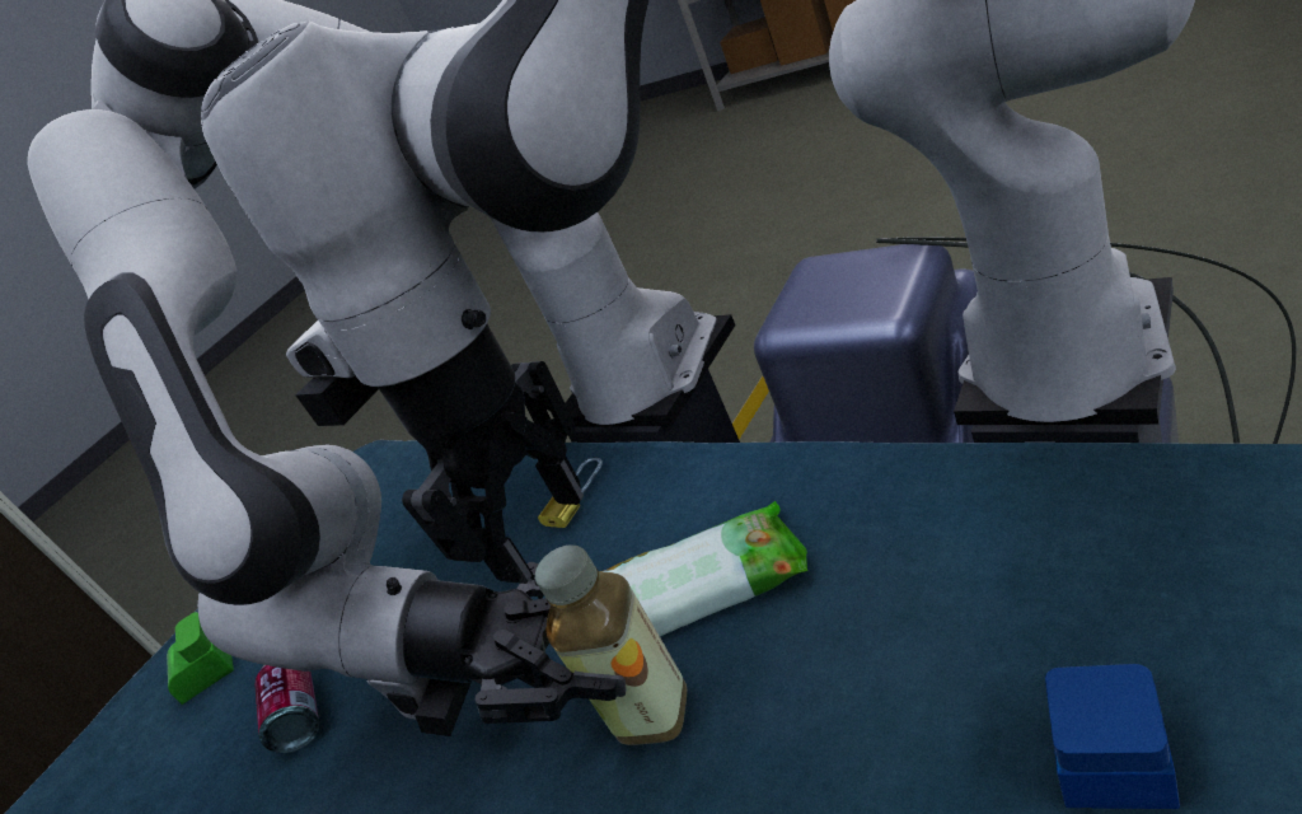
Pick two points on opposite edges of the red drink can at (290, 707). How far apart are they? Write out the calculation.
Real span ≈ 5.4 cm
Endpoints: (256, 710), (316, 705)
Apparent span = √((316 - 256)² + (710 - 705)²) = 60 px
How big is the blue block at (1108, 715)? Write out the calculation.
Real span ≈ 8.3 cm
Endpoints: (1101, 665), (1121, 808)
Apparent span = √((1121 - 1101)² + (808 - 665)²) = 144 px
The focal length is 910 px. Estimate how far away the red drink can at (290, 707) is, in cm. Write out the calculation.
Depth = focal length · real span / apparent span = 910 · 5.4 / 60 = 81.9 cm
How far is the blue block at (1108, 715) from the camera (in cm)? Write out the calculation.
Depth = focal length · real span / apparent span = 910 · 8.3 / 144 = 52.5 cm
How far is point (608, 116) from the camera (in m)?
0.425
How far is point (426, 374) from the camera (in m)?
0.510
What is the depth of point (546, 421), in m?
0.640
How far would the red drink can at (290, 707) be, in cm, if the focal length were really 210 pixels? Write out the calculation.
Depth = focal length · real span / apparent span = 210 · 5.4 / 60 = 18.9 cm
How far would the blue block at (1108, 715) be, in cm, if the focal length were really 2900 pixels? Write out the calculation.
Depth = focal length · real span / apparent span = 2900 · 8.3 / 144 = 167.2 cm
